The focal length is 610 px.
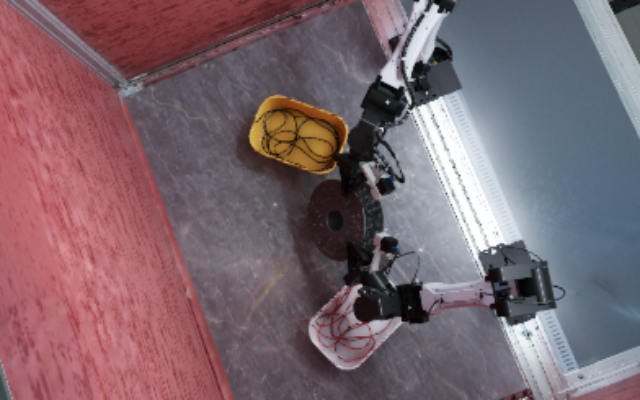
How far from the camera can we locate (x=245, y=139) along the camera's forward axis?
5.442 ft

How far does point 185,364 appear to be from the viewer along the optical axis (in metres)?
1.37

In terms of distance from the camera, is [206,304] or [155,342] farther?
[206,304]

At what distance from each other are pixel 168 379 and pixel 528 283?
28.70 inches

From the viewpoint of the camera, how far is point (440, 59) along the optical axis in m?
1.67

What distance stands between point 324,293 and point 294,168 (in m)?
0.34

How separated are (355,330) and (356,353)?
58 millimetres

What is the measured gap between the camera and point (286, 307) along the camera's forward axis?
159.1 centimetres

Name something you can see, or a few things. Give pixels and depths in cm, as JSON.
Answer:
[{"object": "white box", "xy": [379, 325], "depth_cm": 157.0}, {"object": "yellow box", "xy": [281, 103], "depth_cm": 164.0}]

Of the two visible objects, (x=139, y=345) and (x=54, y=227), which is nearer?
(x=54, y=227)

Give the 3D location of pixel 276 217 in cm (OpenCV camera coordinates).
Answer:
(-11.6, 4.8, 162.5)

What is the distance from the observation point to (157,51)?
167.9 cm

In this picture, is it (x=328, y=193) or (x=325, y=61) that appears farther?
(x=325, y=61)

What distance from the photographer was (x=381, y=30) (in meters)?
1.68

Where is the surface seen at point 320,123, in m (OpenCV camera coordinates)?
(0.002, -0.206, 1.651)

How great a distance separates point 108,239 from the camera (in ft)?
3.90

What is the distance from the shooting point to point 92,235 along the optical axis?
111.0 cm

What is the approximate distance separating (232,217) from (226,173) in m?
0.12
